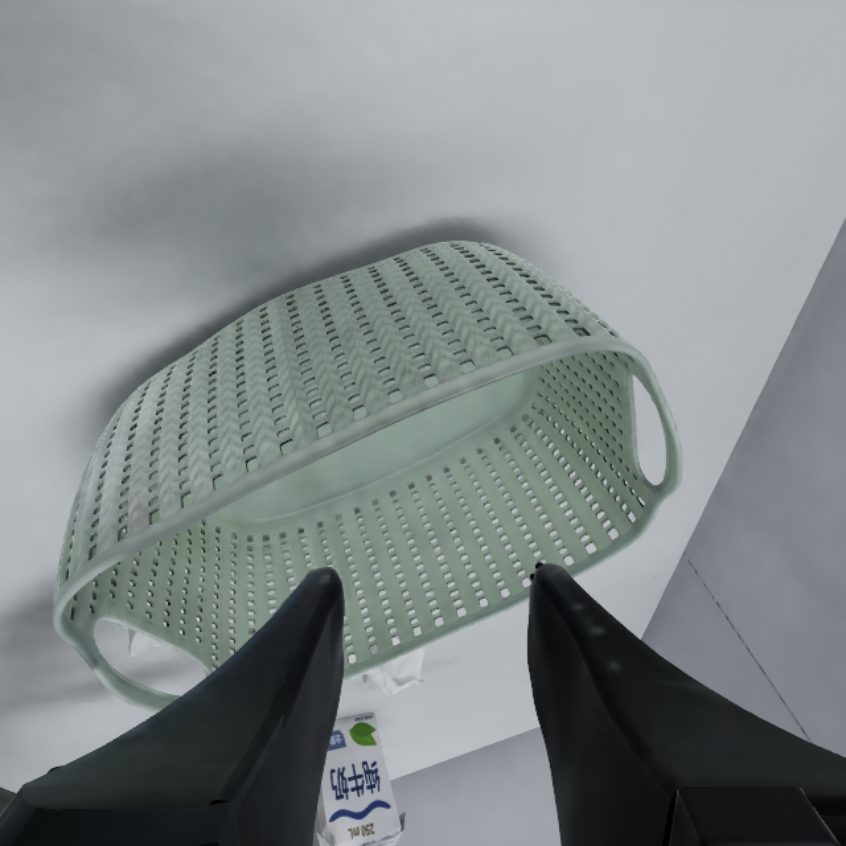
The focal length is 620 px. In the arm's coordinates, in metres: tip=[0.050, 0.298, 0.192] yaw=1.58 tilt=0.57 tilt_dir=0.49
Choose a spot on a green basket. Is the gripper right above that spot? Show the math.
Green basket: at (374, 372)
Spot straight below the gripper: (302, 227)
Error right in the image ≈ 0.008 m
Error up in the image ≈ -0.007 m
Image right, in the arm's axes = (cos(yaw), sin(yaw)) = (cos(1.58), sin(1.58)) = (-0.009, 1.000)
Image up, in the arm's axes = (-sin(yaw), cos(yaw)) = (-1.000, -0.009)
Move = error right × image right + error up × image up = 0.008 × (-0.009, 1.000) + (-0.007) × (-1.000, -0.009) = (0.007, 0.008) m
Goal = tip + move = (0.050, 0.298) + (0.007, 0.008) = (0.057, 0.306) m
Length of the move = √(0.007² + 0.008²) = 0.011 m
Lined up (within 0.02 m)? 0.011 < 0.02, so yes
